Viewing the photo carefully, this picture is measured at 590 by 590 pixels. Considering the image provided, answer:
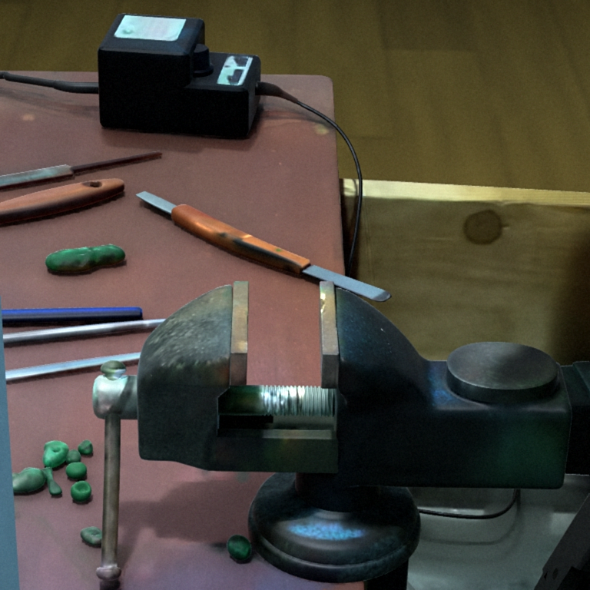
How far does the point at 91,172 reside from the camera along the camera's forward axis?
1090mm

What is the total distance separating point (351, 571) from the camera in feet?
2.452

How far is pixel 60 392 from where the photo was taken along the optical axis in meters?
0.874

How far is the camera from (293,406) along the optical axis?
74.4 centimetres

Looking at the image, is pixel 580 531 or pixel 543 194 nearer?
pixel 580 531

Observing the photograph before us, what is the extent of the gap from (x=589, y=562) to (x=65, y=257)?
331 mm

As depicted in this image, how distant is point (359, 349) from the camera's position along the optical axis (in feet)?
2.352

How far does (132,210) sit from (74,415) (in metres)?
0.218

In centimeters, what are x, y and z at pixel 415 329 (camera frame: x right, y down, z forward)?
(8.1, 2.3, 119.7)

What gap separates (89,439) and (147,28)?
0.393m

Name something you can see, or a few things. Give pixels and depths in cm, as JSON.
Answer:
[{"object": "wax knife", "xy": [200, 225], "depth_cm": 101.2}, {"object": "black bench vice", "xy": [432, 439], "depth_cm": 73.4}, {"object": "small green ball", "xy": [236, 550], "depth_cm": 75.8}, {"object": "wooden handled brush", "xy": [40, 207], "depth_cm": 102.9}]

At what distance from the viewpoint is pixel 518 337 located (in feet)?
3.934

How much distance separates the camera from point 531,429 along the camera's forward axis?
0.732 metres

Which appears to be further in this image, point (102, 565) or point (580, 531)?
point (580, 531)

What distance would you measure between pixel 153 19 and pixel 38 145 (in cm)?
11.8

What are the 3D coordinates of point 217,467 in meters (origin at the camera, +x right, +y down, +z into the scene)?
(-0.033, 0.072, 0.742)

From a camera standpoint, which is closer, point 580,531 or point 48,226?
point 580,531

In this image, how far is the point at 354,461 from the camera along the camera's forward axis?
73.9 cm
